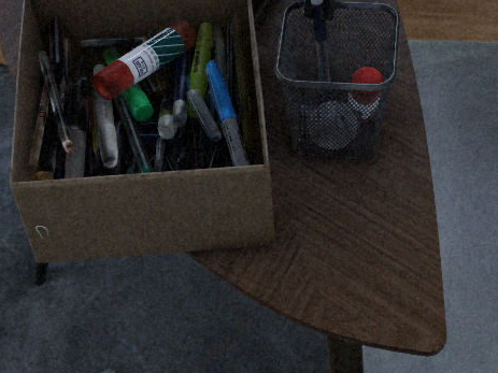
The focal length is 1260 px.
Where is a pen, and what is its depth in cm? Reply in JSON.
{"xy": [129, 125], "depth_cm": 108.9}
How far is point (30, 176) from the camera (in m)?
1.066
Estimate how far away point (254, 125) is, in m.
1.141
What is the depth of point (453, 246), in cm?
143.1
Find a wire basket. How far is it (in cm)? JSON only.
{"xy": [306, 143], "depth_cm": 109.5}
